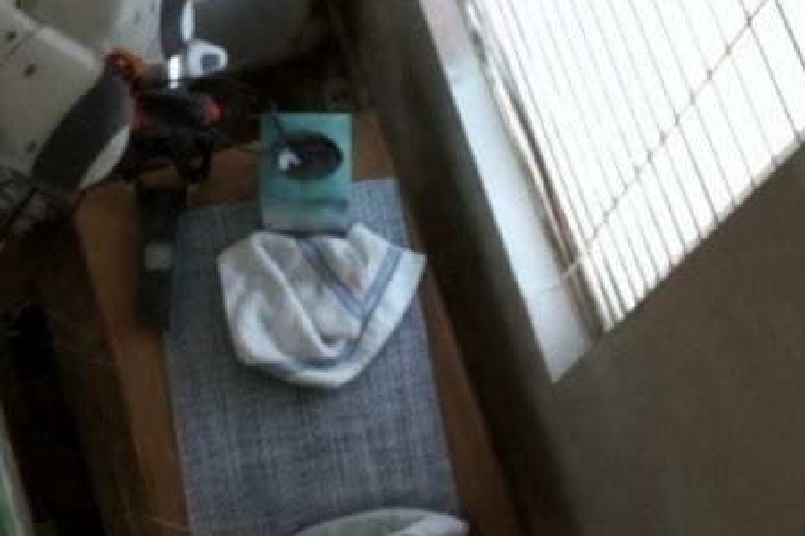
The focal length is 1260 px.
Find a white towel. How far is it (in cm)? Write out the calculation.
Pixel: (302, 295)
Opposite edges: (226, 315), (410, 300)
Size in pixels = sqrt((410 - 226)**2 + (315 - 300)**2) = 185 px
Actual size ~ 23.4 cm
Depth = focal length * actual size / size in pixels = 1260 * 23.4 / 185 = 159.4 cm
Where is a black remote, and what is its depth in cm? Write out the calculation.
Pixel: (166, 258)
Opposite edges: (154, 328), (165, 187)
Size in pixels = sqrt((165 - 154)**2 + (328 - 187)**2) = 141 px
Actual size ~ 18.6 cm
Depth = focal length * actual size / size in pixels = 1260 * 18.6 / 141 = 166.2 cm
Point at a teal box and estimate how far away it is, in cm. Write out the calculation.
Pixel: (320, 181)
Opposite edges: (260, 173), (349, 173)
Size in pixels = 349 - 260 = 89 px
Actual size ~ 10.7 cm
Depth = focal length * actual size / size in pixels = 1260 * 10.7 / 89 = 151.5 cm
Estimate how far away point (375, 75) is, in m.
2.140
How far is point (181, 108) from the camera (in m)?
1.451
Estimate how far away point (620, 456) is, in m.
1.277
